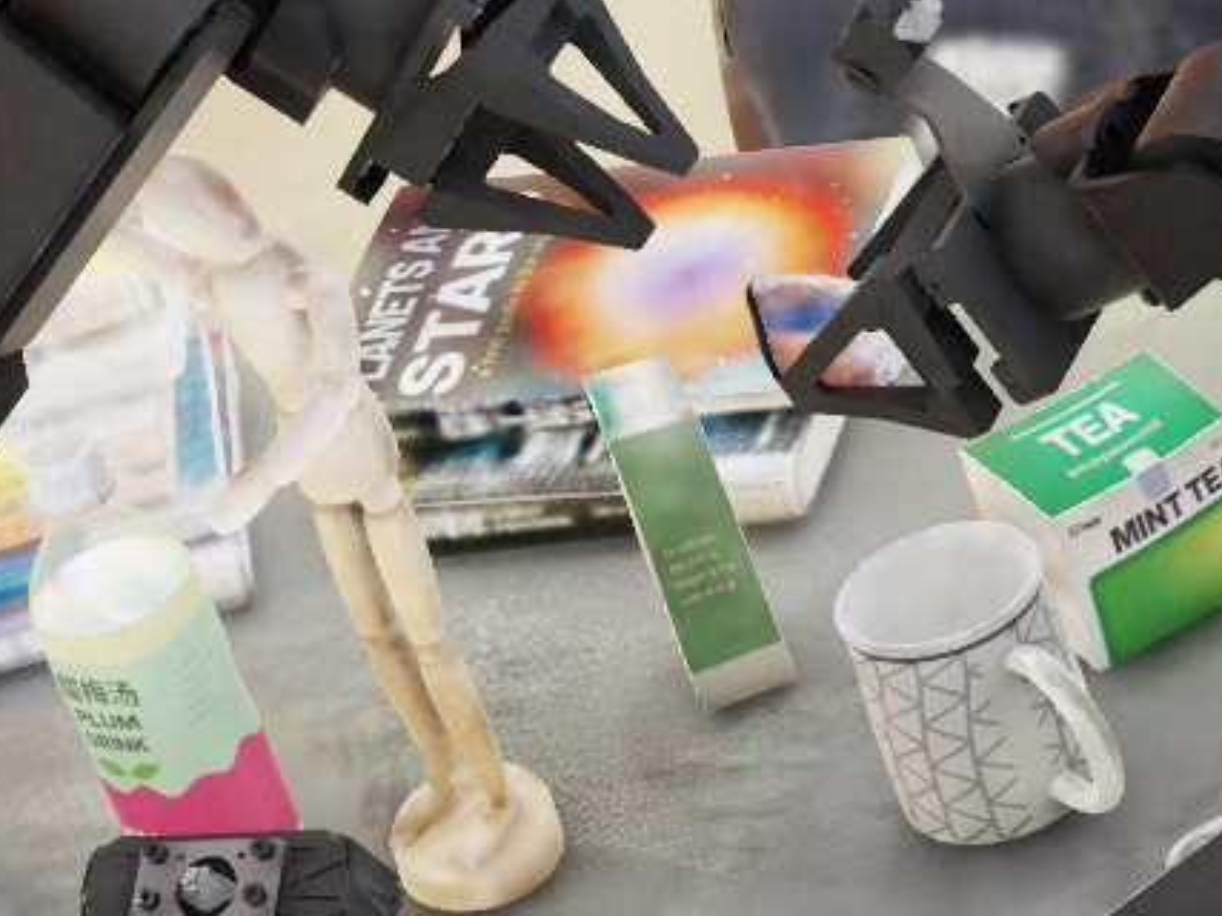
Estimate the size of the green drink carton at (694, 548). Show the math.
Physical span ≈ 13.8 cm
Edge pixels: (625, 363), (749, 695)
Apparent span = √((749 − 625)² + (695 − 363)²) = 354 px
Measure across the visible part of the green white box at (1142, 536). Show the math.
Physical span ≈ 9.9 cm
Edge pixels: (1064, 395), (1190, 623)
Apparent span = √((1190 − 1064)² + (623 − 395)²) = 260 px
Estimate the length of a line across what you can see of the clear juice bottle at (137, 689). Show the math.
Physical span ≈ 6.2 cm
Edge pixels: (75, 715), (230, 652)
Apparent span = √((230 − 75)² + (715 − 652)²) = 167 px
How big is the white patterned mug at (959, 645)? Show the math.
Physical span ≈ 11.8 cm
Edge pixels: (917, 532), (1030, 832)
Apparent span = √((1030 − 917)² + (832 − 532)²) = 321 px
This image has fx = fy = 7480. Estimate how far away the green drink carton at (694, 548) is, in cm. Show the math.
Depth = focal length × physical span / apparent span = 7480 × 13.8 / 354 = 291.6 cm
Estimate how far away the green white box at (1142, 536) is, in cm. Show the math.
Depth = focal length × physical span / apparent span = 7480 × 9.9 / 260 = 284.8 cm
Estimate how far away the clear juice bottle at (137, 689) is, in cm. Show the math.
Depth = focal length × physical span / apparent span = 7480 × 6.2 / 167 = 277.7 cm
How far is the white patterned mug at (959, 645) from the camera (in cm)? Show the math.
Depth = focal length × physical span / apparent span = 7480 × 11.8 / 321 = 275.0 cm
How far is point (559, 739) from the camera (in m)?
2.87
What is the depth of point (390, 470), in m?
2.72
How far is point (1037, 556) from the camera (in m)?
2.71
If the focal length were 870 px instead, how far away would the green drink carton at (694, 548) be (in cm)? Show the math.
Depth = focal length × physical span / apparent span = 870 × 13.8 / 354 = 33.9 cm
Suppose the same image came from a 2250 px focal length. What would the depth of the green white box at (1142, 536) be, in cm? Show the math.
Depth = focal length × physical span / apparent span = 2250 × 9.9 / 260 = 85.7 cm
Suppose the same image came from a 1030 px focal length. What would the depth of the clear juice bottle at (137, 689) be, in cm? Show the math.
Depth = focal length × physical span / apparent span = 1030 × 6.2 / 167 = 38.2 cm
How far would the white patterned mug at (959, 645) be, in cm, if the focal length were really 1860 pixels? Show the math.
Depth = focal length × physical span / apparent span = 1860 × 11.8 / 321 = 68.4 cm
